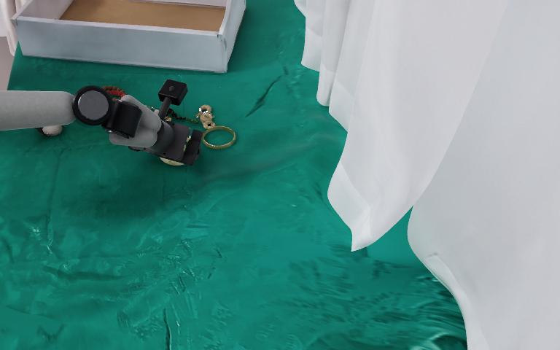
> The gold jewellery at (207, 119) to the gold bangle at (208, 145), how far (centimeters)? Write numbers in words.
eight centimetres
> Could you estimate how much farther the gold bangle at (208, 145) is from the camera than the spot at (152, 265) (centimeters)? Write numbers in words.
twenty-three centimetres
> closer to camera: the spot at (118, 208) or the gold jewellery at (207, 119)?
the spot at (118, 208)
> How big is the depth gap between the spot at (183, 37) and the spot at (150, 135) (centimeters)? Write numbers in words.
thirty-two centimetres
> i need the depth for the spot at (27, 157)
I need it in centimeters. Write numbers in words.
one hundred twenty-one centimetres
